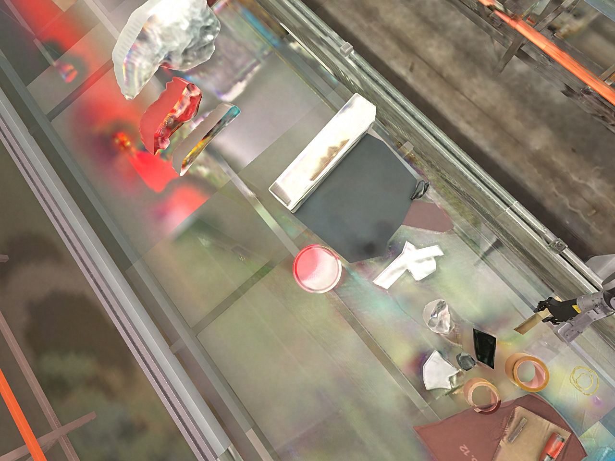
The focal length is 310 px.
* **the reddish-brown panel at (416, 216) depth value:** 46.2in
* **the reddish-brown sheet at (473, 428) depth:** 40.7in
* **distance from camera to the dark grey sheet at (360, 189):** 48.1in
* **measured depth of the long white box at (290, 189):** 44.4in
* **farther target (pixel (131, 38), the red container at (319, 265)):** pixel (131, 38)
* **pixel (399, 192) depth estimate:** 47.1in
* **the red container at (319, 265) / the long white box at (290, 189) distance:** 12.0in
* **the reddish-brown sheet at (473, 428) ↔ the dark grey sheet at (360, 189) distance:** 35.3in
